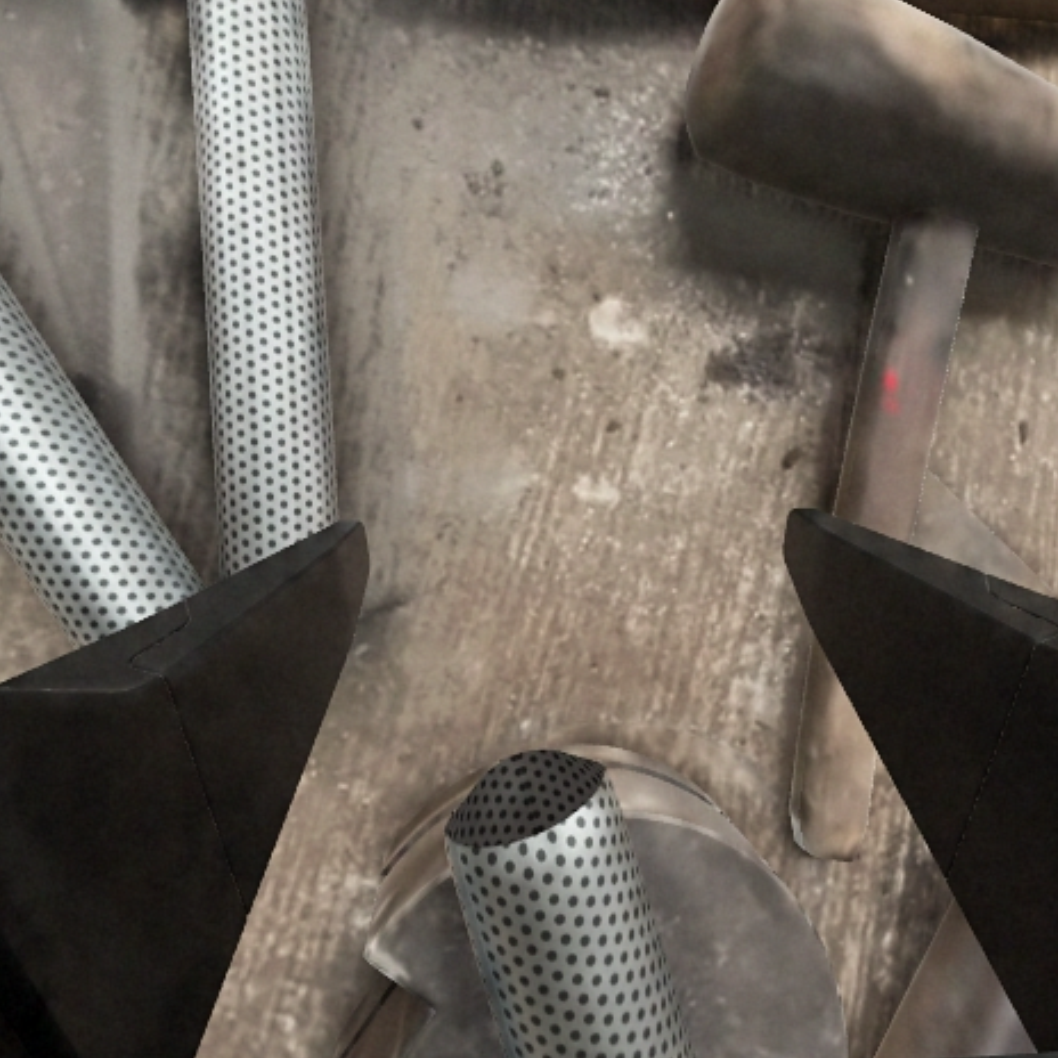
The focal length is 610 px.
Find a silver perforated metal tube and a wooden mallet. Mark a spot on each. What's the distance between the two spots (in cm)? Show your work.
Silver perforated metal tube: at (539, 924), depth ≈ 14.8 cm
Wooden mallet: at (942, 151), depth ≈ 23.2 cm
Difference across the image ≈ 27.8 cm
Depth difference = 23.2 - 14.8 = 8.4 cm
Total distance = √(difference across the image² + depth difference²) = √(27.8² + 8.4²) = 29.0 cm
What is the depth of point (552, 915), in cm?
14.8
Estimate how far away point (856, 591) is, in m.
0.091
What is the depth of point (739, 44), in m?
0.216
